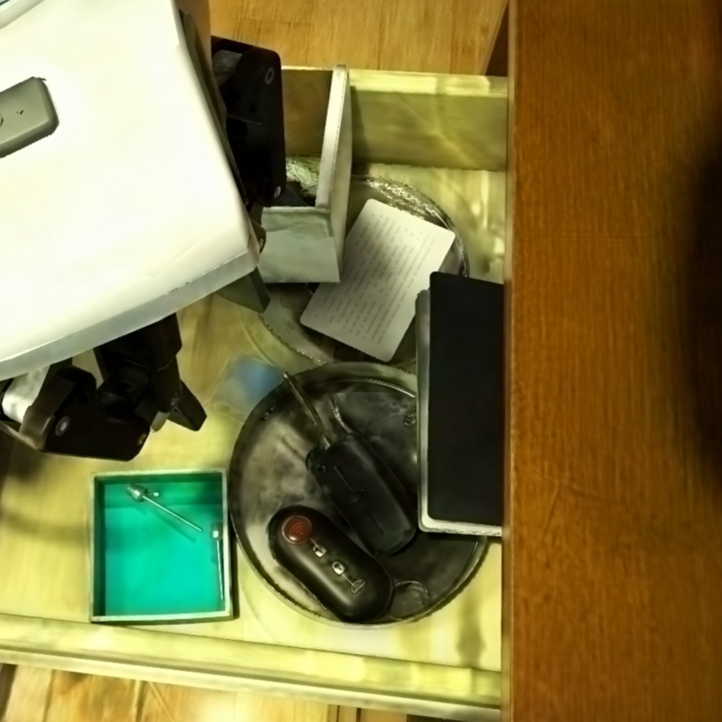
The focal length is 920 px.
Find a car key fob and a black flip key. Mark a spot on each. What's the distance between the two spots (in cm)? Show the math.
Car key fob: at (356, 577), depth ≈ 43.2 cm
Black flip key: at (366, 501), depth ≈ 44.1 cm
Offset in the image plane ≈ 3.5 cm
Depth offset = 44.1 - 43.2 = 0.9 cm
Straight-line distance = √(offset in the image plane² + depth offset²) = √(3.5² + 0.9²) = 3.6 cm
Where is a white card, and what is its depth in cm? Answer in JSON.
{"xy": [389, 288], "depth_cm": 49.9}
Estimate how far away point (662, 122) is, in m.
0.396
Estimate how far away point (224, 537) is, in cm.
44.6
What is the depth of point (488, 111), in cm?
48.1
